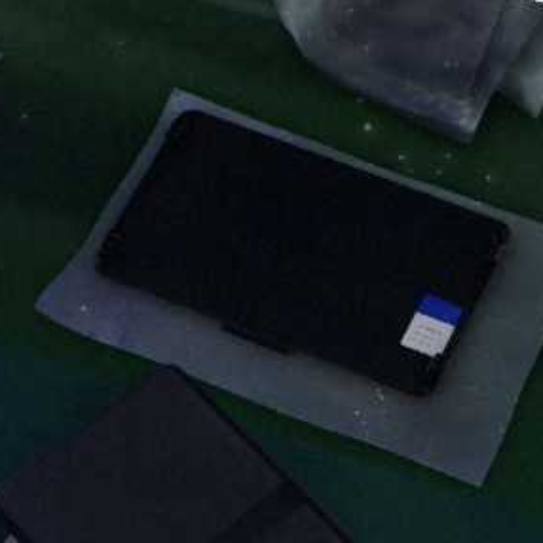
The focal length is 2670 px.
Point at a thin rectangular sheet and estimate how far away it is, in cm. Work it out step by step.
Location: (507, 346)
Opposite edges: (108, 204), (533, 363)
Apparent size = sqrt((533 - 108)^2 + (363 - 204)^2) = 454 px
True size: about 42.7 cm
Distance = focal length * true size / apparent size = 2670 * 42.7 / 454 = 251.1 cm
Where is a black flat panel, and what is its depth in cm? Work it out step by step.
Location: (420, 285)
Opposite edges: (132, 192), (470, 316)
Apparent size = sqrt((470 - 132)^2 + (316 - 192)^2) = 360 px
True size: about 34.0 cm
Distance = focal length * true size / apparent size = 2670 * 34.0 / 360 = 252.2 cm
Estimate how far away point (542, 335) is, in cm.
240.5
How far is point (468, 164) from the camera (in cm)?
251.1
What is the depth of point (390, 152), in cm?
251.9
